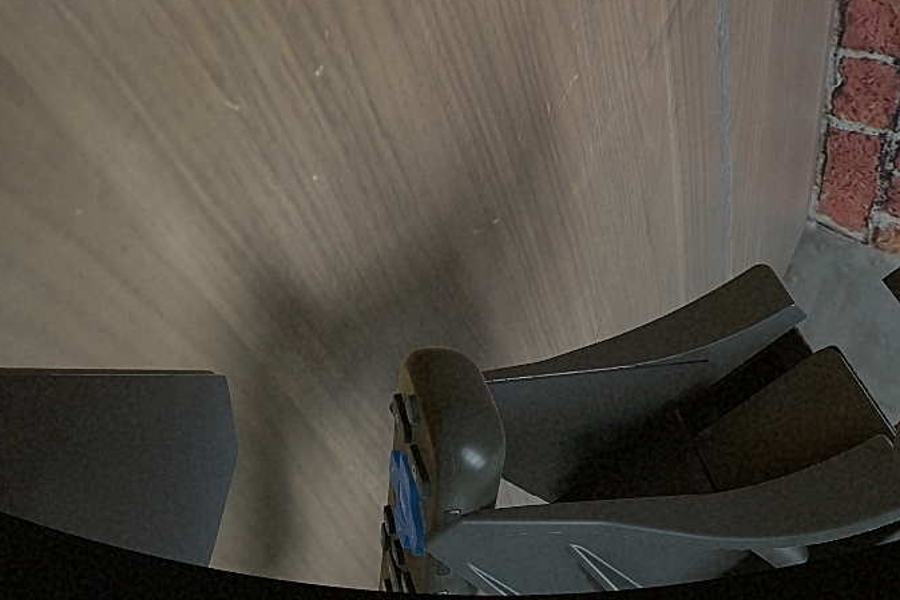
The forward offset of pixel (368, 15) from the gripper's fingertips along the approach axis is 0.21 meters.
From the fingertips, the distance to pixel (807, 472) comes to 0.19 meters.
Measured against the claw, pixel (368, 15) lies left.
